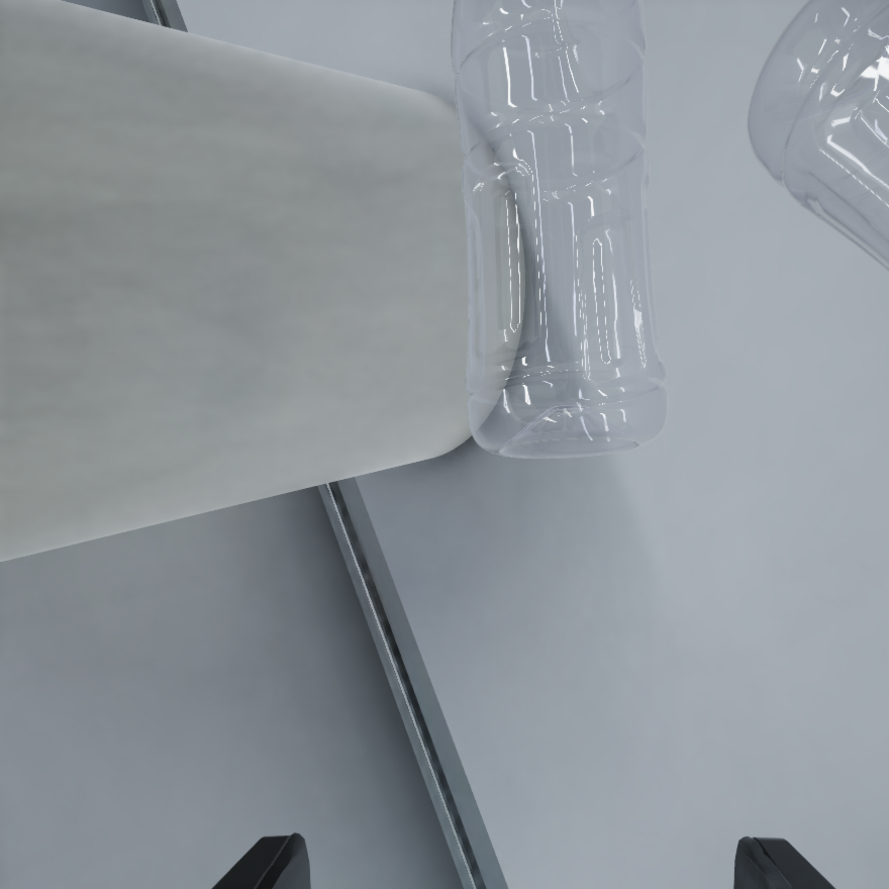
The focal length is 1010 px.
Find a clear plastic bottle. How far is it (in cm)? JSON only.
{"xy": [601, 388], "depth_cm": 29.4}
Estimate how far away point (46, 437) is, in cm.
27.5
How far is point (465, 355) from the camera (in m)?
0.383
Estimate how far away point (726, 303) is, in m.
0.334
